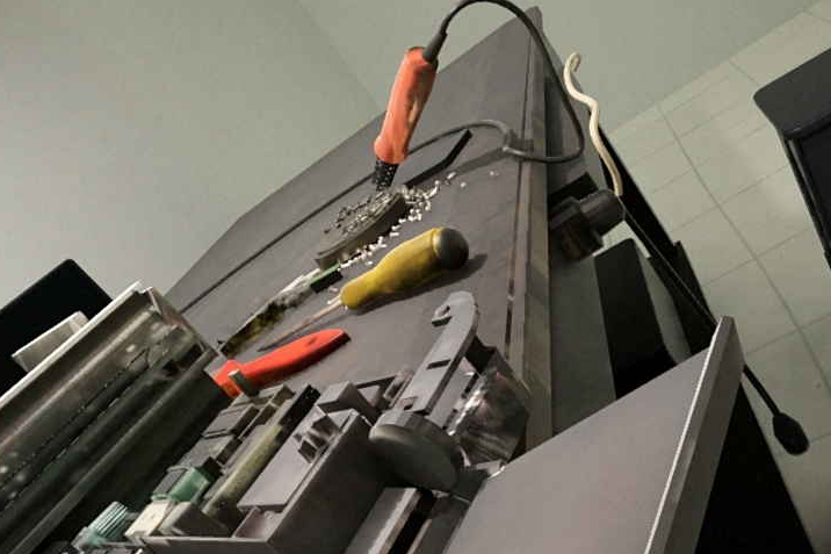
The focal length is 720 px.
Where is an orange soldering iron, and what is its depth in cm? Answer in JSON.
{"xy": [402, 126], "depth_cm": 58.4}
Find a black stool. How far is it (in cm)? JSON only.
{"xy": [826, 150], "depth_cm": 93.7}
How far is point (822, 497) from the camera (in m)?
1.019
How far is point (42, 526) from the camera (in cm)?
31.1
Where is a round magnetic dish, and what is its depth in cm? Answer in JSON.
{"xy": [354, 230], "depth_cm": 60.9}
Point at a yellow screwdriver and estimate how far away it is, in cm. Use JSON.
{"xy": [433, 251], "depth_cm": 41.1}
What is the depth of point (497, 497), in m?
0.192
